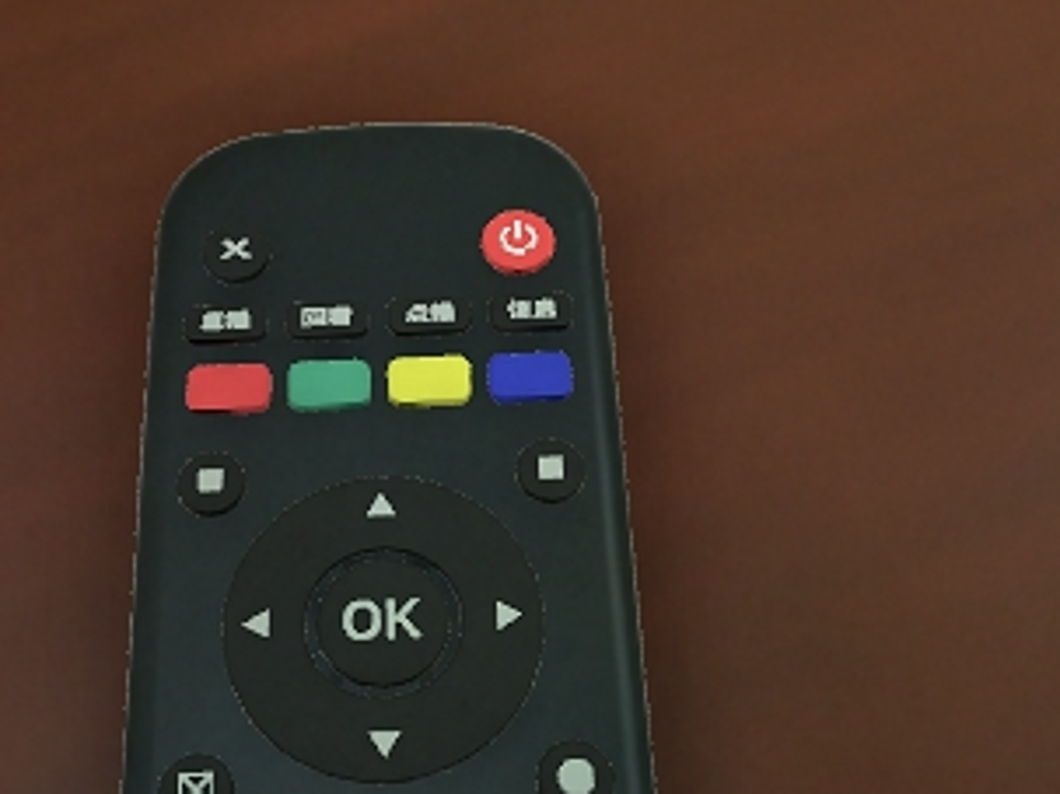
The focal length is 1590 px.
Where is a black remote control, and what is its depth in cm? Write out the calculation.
Location: (372, 610)
Edges: (137, 533), (633, 533)
Apparent size = 633 − 137 = 496 px
True size ≈ 4.2 cm
Distance from the camera = focal length × true size / apparent size = 1590 × 4.2 / 496 = 13.5 cm
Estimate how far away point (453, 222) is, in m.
0.150
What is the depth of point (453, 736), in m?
0.122
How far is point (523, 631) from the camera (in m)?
0.127
